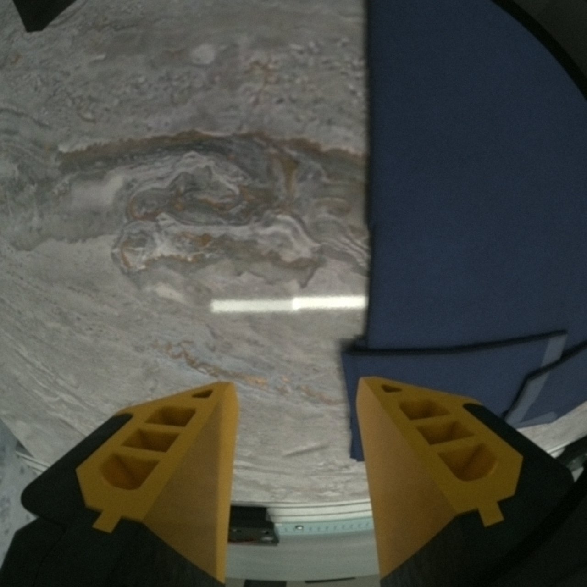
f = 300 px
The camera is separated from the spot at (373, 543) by 36.7 cm.
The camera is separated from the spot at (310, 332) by 15.8 cm.
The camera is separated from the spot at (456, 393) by 17.1 cm.
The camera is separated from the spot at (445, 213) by 12.2 cm.
